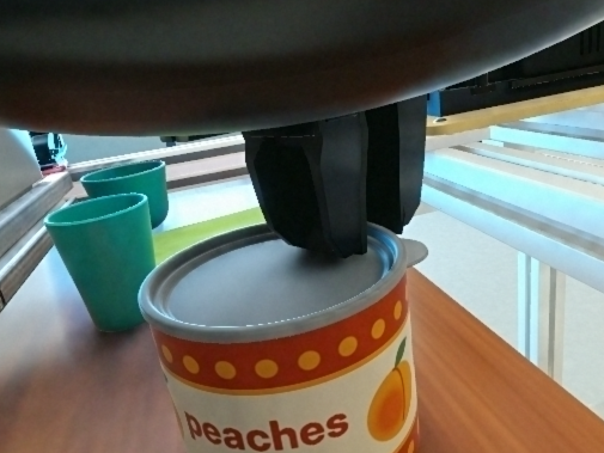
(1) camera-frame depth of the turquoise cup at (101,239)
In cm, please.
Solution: Around 19.2 cm.
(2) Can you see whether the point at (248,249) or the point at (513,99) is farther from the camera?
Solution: I think the point at (513,99).
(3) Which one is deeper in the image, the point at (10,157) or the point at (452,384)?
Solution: Probably the point at (10,157).
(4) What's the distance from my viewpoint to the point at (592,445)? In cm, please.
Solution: It's 11.5 cm away.
